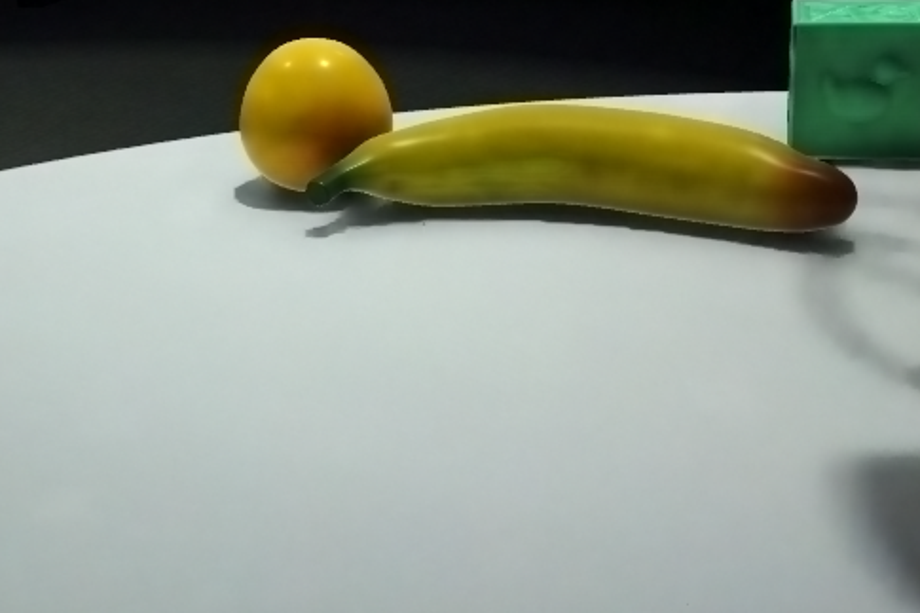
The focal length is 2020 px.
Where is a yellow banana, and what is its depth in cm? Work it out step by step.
Position in the image: (668, 177)
Opposite edges: (355, 149), (851, 178)
Size in the image = sqrt((851 - 355)^2 + (178 - 149)^2) = 497 px
Real size ≈ 17.0 cm
Distance from the camera = focal length * real size / size in the image = 2020 * 17.0 / 497 = 69.1 cm
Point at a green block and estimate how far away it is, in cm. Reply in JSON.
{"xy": [860, 112], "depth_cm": 76.4}
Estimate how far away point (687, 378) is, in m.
0.566
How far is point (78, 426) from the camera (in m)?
0.554
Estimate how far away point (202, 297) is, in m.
0.655
